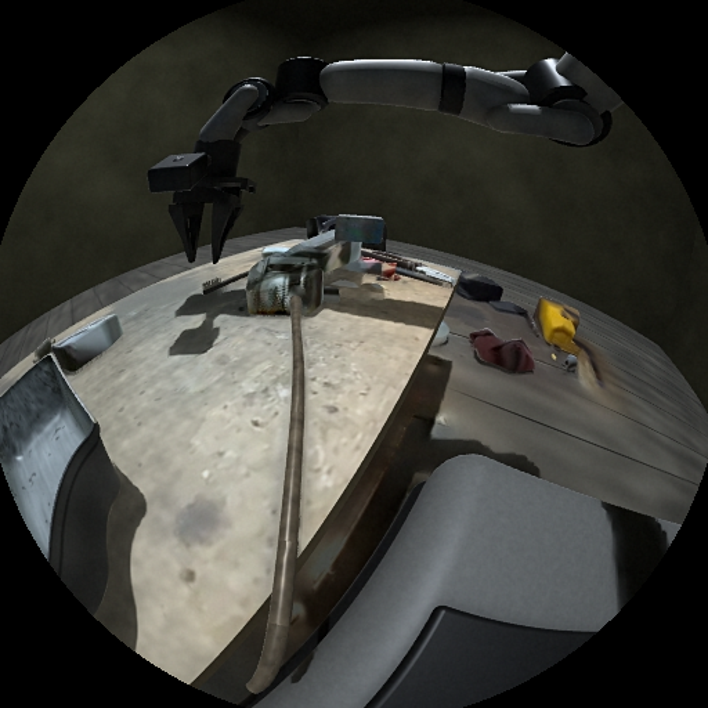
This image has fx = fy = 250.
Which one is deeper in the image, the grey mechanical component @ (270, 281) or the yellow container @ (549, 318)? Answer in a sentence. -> The yellow container is further.
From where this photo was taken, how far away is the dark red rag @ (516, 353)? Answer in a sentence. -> The camera is 59.6 cm from the dark red rag @ (516, 353).
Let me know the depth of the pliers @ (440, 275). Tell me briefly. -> Depth: 38.4 cm.
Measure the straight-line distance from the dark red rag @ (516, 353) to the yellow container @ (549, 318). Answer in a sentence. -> They're about 40.6 cm apart.
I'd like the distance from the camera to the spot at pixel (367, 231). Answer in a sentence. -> I'd say 29.1 cm.
